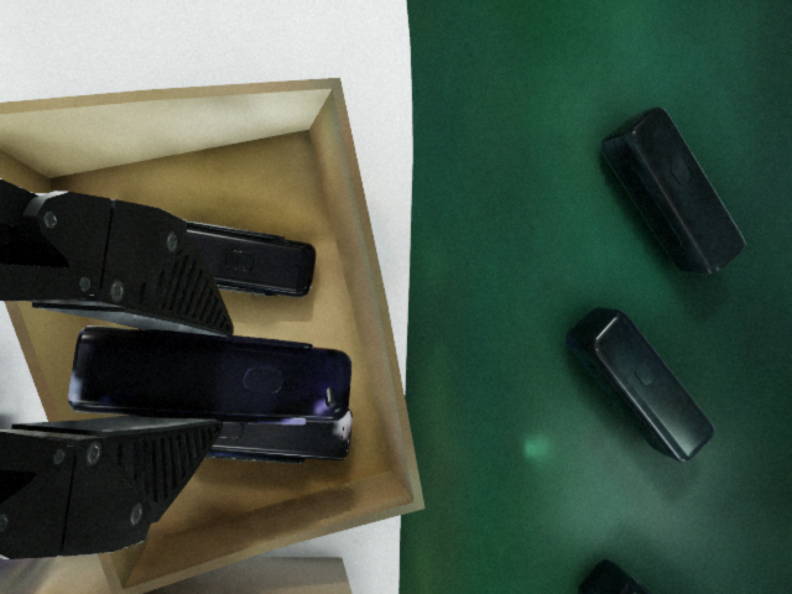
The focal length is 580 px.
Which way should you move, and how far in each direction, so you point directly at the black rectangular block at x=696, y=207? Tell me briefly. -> Roughly 223 mm right and 94 mm up.
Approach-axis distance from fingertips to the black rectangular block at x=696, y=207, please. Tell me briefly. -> Approximately 129 mm.
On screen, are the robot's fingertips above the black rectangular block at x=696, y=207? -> No.
